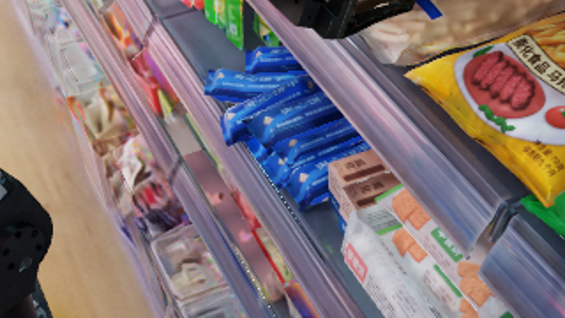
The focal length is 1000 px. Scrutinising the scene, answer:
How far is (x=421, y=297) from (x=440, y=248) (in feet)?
0.174

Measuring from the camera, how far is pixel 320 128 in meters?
1.217

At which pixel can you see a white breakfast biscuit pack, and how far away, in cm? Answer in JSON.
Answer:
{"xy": [403, 304], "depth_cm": 99.1}

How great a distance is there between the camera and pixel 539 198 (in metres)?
0.679

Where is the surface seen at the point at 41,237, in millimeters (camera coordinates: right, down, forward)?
(-164, 53, 675)

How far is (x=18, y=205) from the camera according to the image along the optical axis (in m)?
0.659

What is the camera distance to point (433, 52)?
2.699ft

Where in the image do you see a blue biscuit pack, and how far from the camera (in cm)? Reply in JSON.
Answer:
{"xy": [316, 106], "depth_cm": 121.7}

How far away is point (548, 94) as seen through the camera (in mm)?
713

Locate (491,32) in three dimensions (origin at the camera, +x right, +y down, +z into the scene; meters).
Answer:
(0.170, -0.102, 0.834)

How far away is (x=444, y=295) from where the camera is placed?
39.74 inches

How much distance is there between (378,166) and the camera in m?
1.153

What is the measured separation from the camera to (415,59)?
822 mm

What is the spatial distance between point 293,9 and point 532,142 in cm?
19.9
